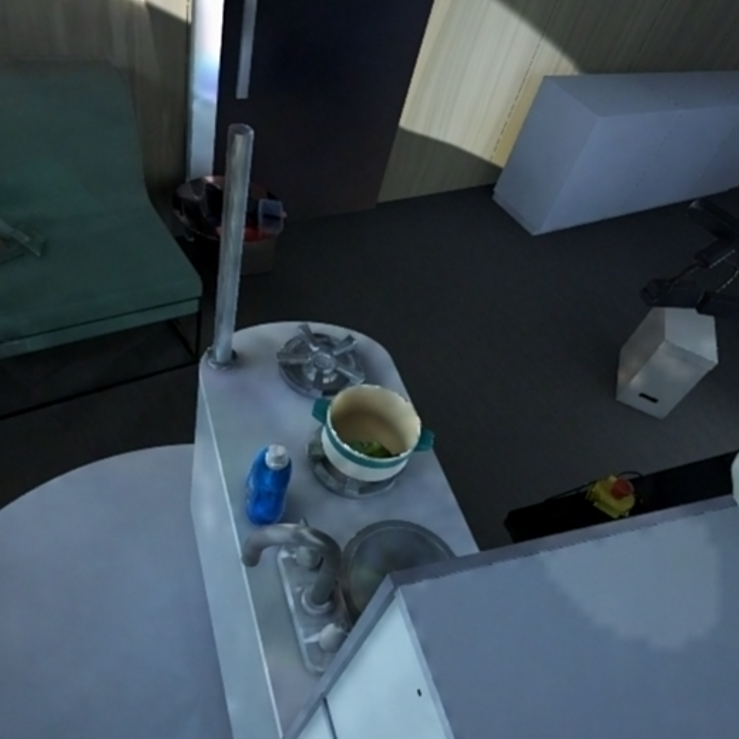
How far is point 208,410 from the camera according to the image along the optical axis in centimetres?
85.7

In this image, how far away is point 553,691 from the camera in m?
0.322

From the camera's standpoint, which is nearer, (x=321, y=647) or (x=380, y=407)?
(x=321, y=647)

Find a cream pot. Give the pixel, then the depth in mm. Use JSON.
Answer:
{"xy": [343, 425], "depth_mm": 860}

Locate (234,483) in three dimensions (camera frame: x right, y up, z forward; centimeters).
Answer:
(-17.2, -14.5, 79.0)

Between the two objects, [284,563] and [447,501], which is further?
[447,501]

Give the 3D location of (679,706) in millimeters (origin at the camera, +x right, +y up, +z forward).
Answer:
(172, -187, 333)

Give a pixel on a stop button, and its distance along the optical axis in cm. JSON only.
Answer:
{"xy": [615, 499], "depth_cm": 126.2}

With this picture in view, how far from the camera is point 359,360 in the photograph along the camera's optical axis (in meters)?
0.977

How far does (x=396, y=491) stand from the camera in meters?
0.841

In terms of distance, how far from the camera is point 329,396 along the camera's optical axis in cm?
91.3

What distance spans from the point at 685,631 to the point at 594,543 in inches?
2.81

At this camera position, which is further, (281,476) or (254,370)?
(254,370)

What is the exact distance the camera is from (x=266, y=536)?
1.929 ft

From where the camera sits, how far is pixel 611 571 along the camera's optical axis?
383mm

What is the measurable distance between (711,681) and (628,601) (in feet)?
0.196

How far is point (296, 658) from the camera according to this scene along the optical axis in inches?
26.08

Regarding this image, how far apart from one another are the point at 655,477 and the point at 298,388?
938 millimetres

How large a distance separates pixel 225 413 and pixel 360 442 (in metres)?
0.192

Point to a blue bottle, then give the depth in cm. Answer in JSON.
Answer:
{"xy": [264, 479], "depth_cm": 69.7}
